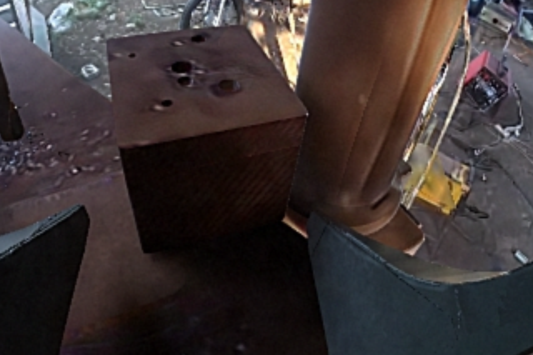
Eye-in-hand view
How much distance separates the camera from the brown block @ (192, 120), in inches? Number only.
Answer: 4.9
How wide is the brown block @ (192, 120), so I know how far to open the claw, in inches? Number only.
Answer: 2.5
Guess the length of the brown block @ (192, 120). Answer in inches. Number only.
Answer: 3.6
